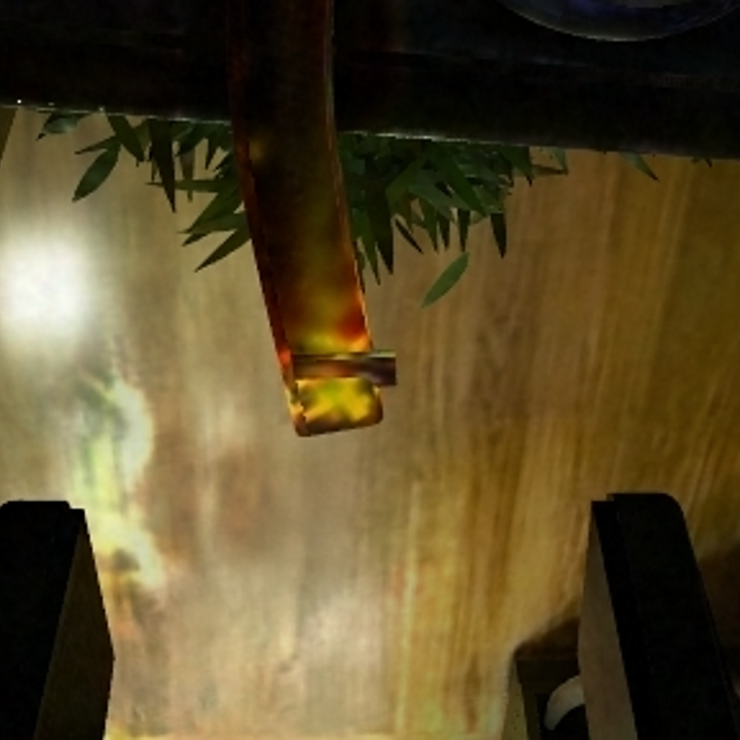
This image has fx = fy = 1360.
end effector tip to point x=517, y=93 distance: 47 mm
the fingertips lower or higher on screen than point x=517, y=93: lower
